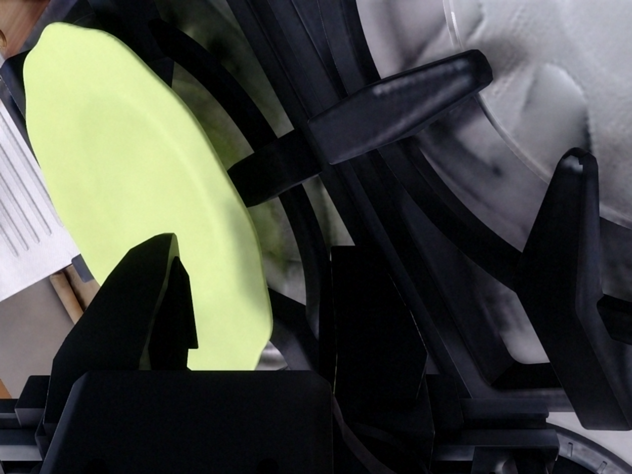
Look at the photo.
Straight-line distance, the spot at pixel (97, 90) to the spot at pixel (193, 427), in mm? 120 mm
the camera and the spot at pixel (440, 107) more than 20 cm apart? no
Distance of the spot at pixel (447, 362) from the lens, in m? 0.158 m
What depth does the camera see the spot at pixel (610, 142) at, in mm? 112 mm
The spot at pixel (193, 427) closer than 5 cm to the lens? no
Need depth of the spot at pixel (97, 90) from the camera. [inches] 6.7 in
